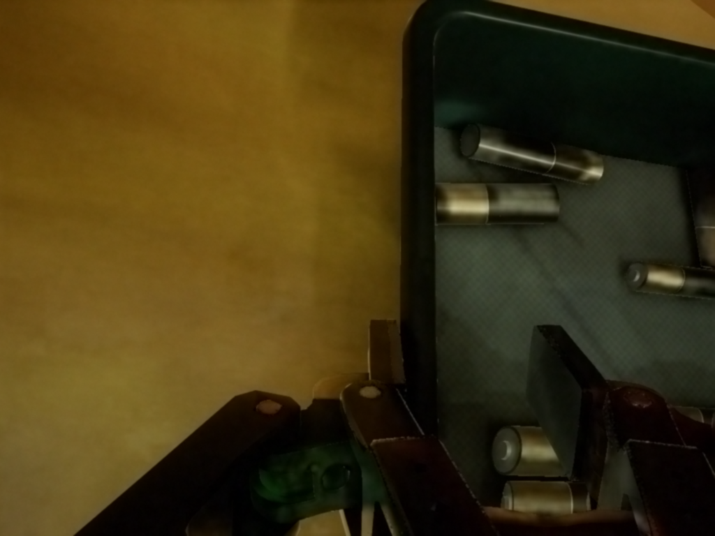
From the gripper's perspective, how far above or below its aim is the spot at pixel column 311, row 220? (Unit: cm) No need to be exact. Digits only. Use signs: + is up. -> 2
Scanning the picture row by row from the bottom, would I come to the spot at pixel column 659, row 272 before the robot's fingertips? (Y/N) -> N.
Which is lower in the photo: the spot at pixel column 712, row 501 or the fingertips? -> The spot at pixel column 712, row 501.
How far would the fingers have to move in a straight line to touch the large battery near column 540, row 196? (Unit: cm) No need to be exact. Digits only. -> 8
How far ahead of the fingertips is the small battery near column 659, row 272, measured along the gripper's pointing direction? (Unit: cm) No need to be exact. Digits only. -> 7
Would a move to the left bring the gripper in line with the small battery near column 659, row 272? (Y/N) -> N.
